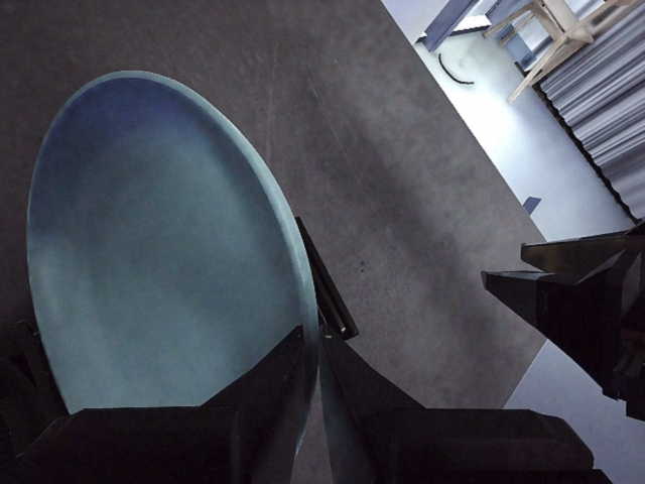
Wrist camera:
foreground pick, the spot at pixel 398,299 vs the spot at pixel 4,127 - The spot at pixel 4,127.
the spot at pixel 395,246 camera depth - 46.9 cm.
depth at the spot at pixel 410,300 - 44.7 cm.
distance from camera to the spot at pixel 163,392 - 19.8 cm.
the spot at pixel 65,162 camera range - 19.5 cm.
